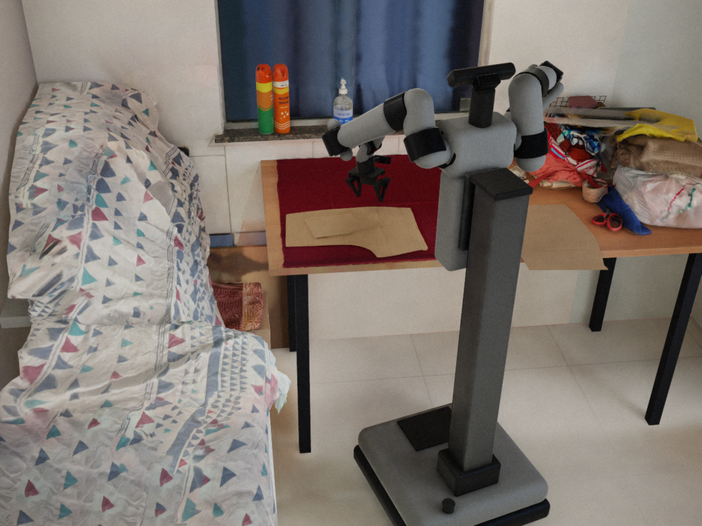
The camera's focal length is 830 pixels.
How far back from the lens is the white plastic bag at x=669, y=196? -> 2.59 m
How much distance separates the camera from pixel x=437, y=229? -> 2.27 m
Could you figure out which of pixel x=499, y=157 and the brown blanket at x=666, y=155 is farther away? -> the brown blanket at x=666, y=155
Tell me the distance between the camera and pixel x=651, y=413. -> 3.07 m
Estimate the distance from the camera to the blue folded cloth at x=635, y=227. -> 2.61 m
